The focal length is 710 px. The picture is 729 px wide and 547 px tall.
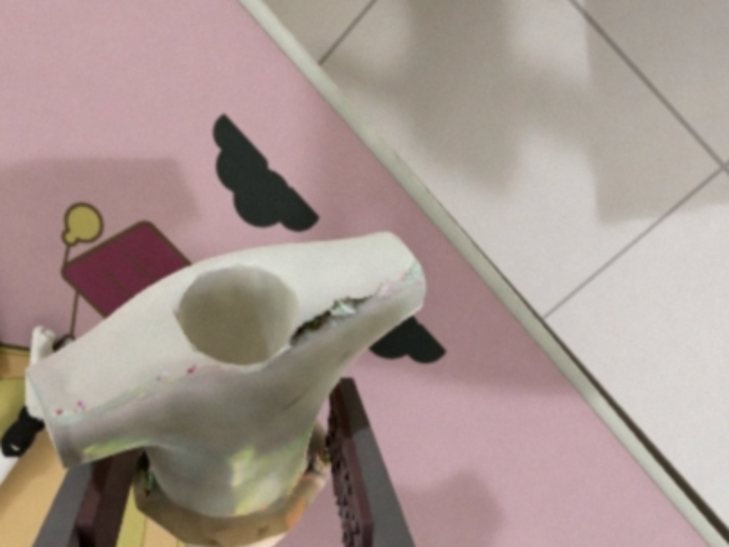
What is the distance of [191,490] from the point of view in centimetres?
15.1

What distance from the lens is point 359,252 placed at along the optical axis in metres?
0.142

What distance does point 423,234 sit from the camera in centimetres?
22.6

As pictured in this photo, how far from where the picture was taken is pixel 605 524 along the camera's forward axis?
0.834ft

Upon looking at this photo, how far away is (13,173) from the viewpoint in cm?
21.7

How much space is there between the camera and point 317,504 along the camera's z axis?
251 mm

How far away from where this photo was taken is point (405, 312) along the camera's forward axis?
147 mm

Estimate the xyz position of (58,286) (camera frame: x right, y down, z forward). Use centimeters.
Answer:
(-10.3, 0.4, 22.7)

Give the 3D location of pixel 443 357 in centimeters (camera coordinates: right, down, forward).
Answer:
(2.5, 2.8, 23.7)

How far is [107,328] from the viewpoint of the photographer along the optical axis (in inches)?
4.71

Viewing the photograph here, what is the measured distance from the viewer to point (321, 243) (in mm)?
142
